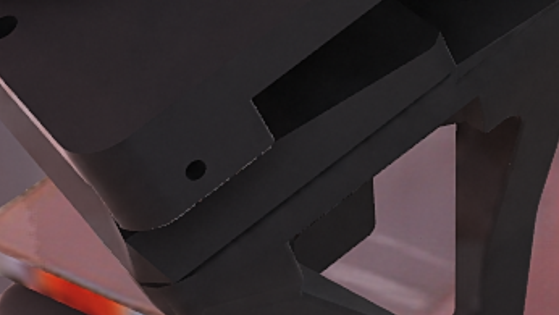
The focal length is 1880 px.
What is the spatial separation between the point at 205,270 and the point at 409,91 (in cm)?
3.2

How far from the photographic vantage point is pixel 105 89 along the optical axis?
0.669 feet

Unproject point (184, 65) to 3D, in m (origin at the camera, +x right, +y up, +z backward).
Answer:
(-0.010, 0.010, -0.201)

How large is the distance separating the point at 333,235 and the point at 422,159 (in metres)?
0.17

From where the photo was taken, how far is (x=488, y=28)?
0.23 meters

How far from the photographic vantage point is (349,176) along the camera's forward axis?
0.23m

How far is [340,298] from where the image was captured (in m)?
0.25

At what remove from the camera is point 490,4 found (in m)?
0.23

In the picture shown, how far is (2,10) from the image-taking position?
222mm

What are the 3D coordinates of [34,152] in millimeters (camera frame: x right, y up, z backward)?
(-32, 1, -245)

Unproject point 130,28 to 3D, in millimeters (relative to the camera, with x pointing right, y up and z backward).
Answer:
(-17, 14, -210)

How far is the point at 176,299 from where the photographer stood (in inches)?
8.74

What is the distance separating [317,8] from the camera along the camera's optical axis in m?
0.20

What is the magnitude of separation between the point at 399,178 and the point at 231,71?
0.28m

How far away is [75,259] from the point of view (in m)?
0.45
